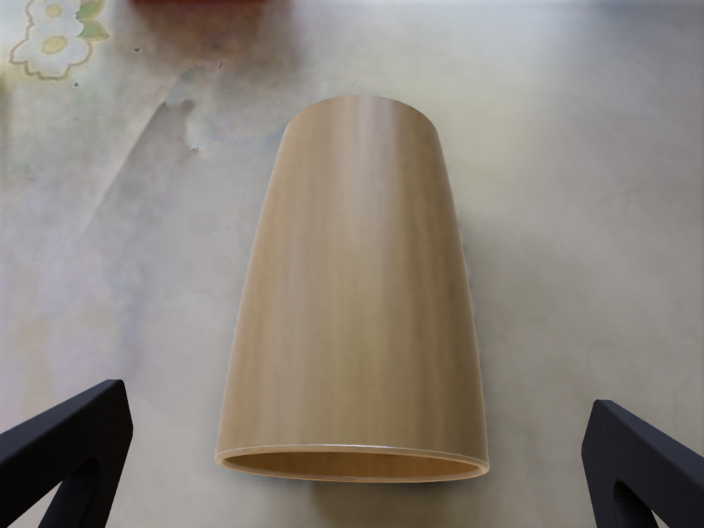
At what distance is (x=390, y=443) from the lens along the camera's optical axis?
0.122 m

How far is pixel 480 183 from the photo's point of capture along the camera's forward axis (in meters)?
0.220

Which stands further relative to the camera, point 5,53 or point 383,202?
point 5,53

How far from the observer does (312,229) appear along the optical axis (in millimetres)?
148

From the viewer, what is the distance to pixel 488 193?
219 mm

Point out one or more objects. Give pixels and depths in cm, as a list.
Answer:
- beige cup (336,212): 14.9 cm

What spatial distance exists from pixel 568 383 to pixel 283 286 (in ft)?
0.351

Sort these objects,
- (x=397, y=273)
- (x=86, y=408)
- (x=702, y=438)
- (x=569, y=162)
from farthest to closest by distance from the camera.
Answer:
(x=569, y=162) > (x=702, y=438) > (x=397, y=273) > (x=86, y=408)

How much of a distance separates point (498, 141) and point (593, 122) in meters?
0.039

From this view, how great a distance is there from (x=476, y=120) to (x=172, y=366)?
0.145m

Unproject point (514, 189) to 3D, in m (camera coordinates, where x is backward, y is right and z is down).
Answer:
(-0.219, 0.061, -0.028)

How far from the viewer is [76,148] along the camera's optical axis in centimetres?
22.6

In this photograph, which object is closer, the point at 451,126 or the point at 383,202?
the point at 383,202

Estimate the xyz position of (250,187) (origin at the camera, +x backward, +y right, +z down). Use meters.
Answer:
(-0.220, -0.038, -0.029)

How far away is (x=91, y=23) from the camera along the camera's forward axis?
247mm

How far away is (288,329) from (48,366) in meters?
0.107

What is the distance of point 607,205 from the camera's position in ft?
0.712

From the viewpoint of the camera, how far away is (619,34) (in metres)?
0.245
